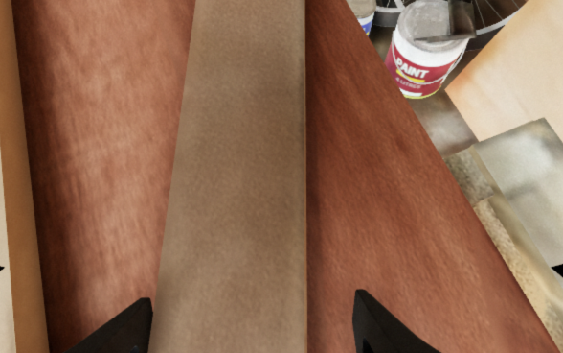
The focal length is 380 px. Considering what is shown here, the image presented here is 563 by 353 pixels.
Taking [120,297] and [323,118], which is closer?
[120,297]

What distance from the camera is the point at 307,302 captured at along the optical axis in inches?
5.52

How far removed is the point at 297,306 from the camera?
0.404ft

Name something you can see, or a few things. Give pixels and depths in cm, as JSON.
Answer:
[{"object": "light brown wooden board", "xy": [236, 292], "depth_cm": 12.5}]

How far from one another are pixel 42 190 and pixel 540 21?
937mm

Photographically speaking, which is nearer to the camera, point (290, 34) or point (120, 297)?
point (120, 297)

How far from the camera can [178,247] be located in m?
0.131

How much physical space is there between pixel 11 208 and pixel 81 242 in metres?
0.028

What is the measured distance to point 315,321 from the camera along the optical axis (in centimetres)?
13.8

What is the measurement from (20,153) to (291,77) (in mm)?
119

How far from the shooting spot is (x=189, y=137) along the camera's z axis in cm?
14.8

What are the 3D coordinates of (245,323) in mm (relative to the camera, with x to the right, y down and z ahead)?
(-11, 47, 121)

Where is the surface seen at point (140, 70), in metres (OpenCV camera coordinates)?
(-0.068, -0.050, 0.183)

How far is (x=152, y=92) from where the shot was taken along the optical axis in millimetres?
178

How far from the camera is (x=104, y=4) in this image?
20.0 centimetres

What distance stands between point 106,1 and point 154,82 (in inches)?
2.40

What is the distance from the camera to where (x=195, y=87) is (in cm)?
15.7

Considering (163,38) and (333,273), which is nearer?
(333,273)
